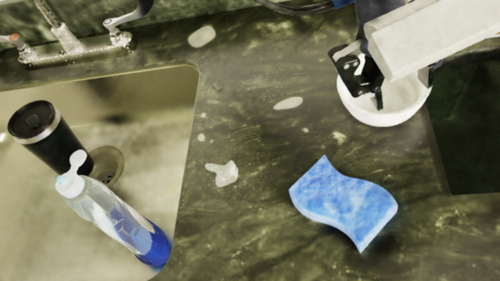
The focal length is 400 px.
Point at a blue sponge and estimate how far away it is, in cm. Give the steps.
Pixel: (318, 187)
Edge pixels: (303, 174), (382, 227)
Span in pixels = sqrt((382 - 303)^2 + (227 - 174)^2) = 95 px
Actual span ≈ 11.2 cm
Distance from the camera = focal length * actual span / span in pixels = 400 * 11.2 / 95 = 47.2 cm
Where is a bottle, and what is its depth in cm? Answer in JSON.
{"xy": [95, 209], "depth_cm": 50.0}
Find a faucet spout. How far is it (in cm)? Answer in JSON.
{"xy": [41, 4], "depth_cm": 69.3}
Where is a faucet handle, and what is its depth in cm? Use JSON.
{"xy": [145, 6], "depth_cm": 70.8}
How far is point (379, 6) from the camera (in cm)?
32.7
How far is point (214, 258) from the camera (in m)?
0.483
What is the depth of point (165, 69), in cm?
73.5
